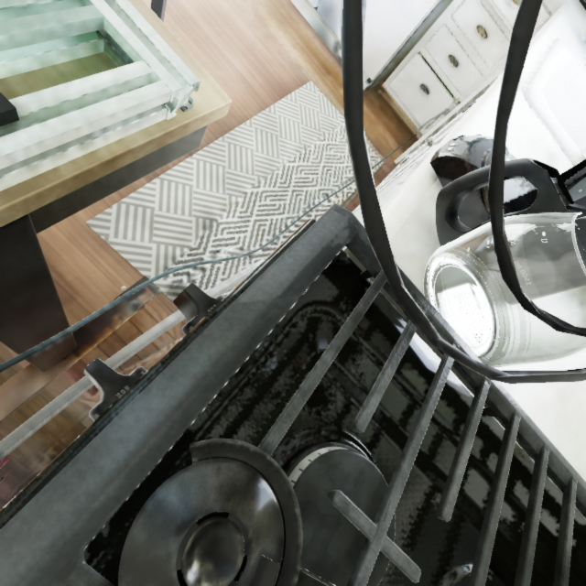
What's the camera's distance to the white cabinet seen at (503,43) in centimetres? Format: JSON
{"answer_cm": 167.7}
Which of the stove seen at (48,539) and the surface at (9,9) is at the front, depth-wise? Format: JSON
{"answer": "stove seen at (48,539)"}
From the camera, how far is the surface at (384,348) in centimetres? Format: JSON
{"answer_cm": 32.6}
Please tell me whether the surface at (424,363) or the surface at (35,124) is farther from the camera. Format: JSON
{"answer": "surface at (424,363)"}
